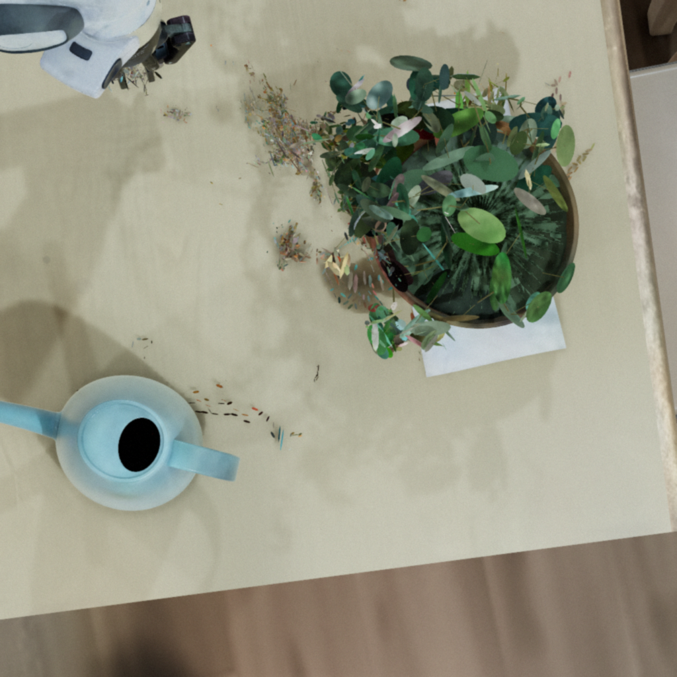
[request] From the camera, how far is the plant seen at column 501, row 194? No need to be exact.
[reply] About 2.2 metres
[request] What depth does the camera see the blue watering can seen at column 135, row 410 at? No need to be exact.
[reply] About 2.1 metres
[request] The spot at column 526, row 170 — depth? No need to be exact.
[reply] About 2.1 metres
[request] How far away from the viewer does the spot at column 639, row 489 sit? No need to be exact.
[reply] About 2.3 metres
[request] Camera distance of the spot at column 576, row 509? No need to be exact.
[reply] About 2.3 metres
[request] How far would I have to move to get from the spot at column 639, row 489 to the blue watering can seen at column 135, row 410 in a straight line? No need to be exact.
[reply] About 0.5 metres
